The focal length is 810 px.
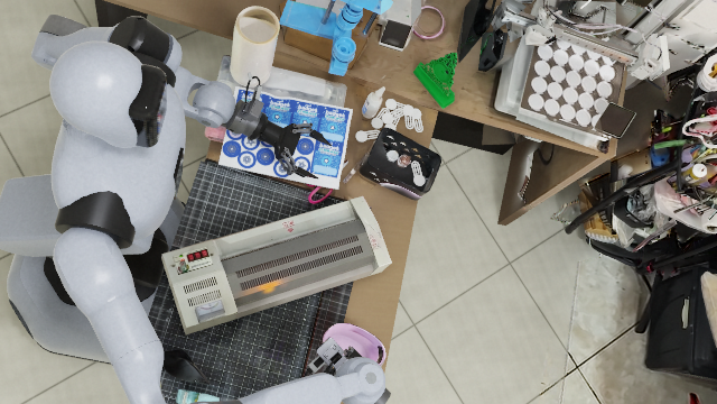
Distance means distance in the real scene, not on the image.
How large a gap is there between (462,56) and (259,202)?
0.656m

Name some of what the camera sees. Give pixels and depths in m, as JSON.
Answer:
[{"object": "cream-white cylinder", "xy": [260, 26], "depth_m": 1.917}, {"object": "green ornate stand", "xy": [441, 83], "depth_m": 2.141}, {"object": "black plastic basket", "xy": [387, 173], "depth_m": 2.099}, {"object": "clear plastic organiser box", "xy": [281, 83], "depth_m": 2.048}, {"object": "bright blue model", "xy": [346, 11], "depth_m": 1.945}]

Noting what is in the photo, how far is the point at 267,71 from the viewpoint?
6.489 feet

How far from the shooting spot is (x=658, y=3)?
205.1 cm

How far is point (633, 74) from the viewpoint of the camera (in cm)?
220.7

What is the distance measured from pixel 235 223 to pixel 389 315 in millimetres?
438

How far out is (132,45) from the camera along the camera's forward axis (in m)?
1.485

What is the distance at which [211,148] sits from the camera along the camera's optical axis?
2015 millimetres

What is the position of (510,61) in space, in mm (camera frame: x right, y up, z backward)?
(425, 393, -2266)

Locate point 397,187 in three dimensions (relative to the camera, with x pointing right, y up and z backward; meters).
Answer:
(0.098, 0.036, -2.055)

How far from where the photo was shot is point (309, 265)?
6.137 feet

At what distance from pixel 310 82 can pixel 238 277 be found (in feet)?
1.818

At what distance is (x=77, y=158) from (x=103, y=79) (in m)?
0.244

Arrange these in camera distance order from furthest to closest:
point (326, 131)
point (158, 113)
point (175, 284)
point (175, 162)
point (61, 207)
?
1. point (326, 131)
2. point (175, 284)
3. point (175, 162)
4. point (61, 207)
5. point (158, 113)

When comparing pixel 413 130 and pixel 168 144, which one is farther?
pixel 413 130

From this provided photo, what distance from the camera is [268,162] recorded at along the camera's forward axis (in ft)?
6.473

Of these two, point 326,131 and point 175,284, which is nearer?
point 175,284

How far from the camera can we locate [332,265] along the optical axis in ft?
6.178
